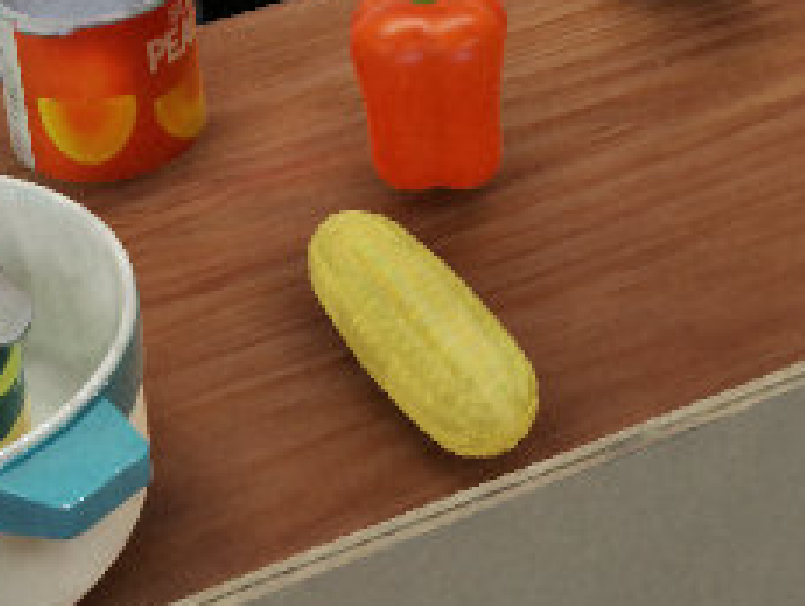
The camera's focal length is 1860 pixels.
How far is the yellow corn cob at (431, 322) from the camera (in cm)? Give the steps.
Physical size ≈ 3.3 cm
Opposite edges: (371, 376), (468, 289)
Apparent size = √((468 − 371)² + (376 − 289)²) = 130 px
Depth = focal length × physical size ÷ apparent size = 1860 × 3.3 ÷ 130 = 47.2 cm
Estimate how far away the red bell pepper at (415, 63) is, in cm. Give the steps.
Physical size ≈ 4.3 cm
Opposite edges: (353, 63), (504, 63)
Apparent size = 504 − 353 = 151 px
Depth = focal length × physical size ÷ apparent size = 1860 × 4.3 ÷ 151 = 53.0 cm
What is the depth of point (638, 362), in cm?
48.1
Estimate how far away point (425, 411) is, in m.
0.445
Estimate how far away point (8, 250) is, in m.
0.481
